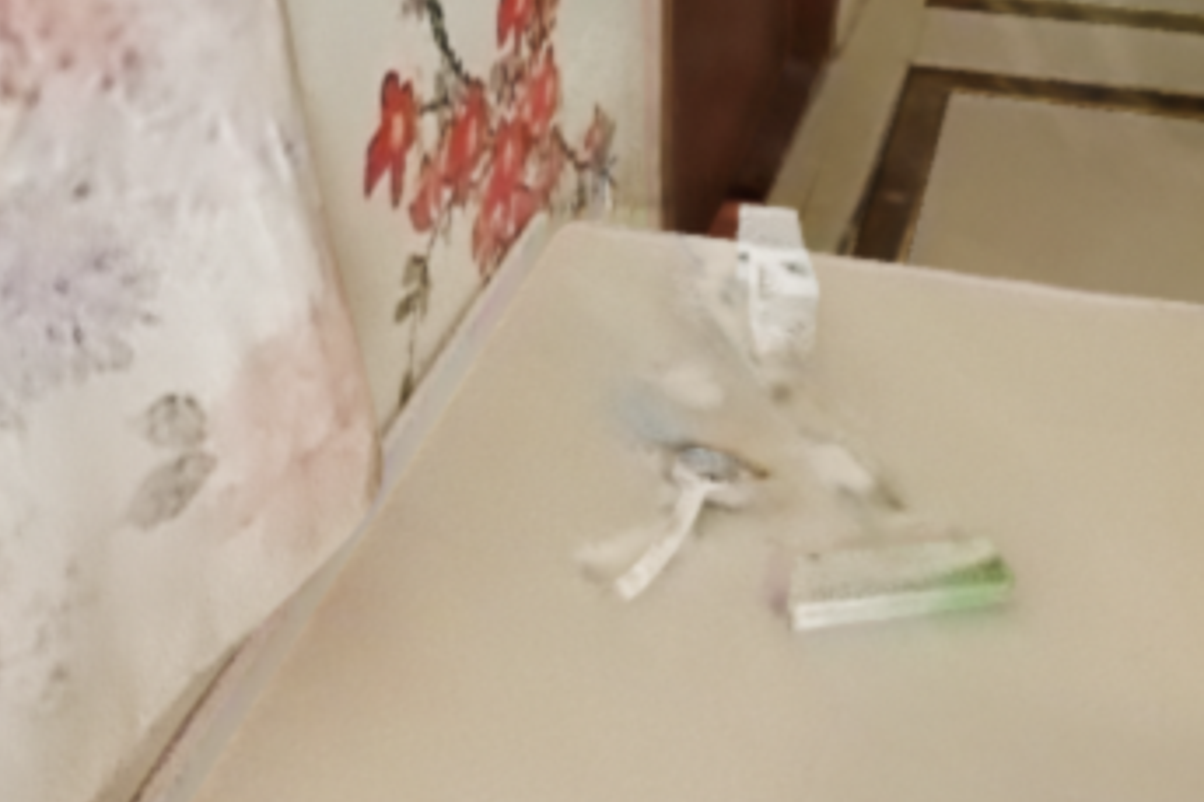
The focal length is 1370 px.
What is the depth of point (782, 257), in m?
0.832
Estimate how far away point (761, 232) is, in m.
0.870
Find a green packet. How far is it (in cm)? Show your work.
Location: (876, 576)
Edges: (791, 594), (1007, 564)
Span in pixels = √((1007 - 791)² + (594 - 564)²) = 218 px
Physical span ≈ 11.1 cm
Depth = focal length × physical span / span in pixels = 1370 × 11.1 / 218 = 69.8 cm
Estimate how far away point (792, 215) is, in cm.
88.5
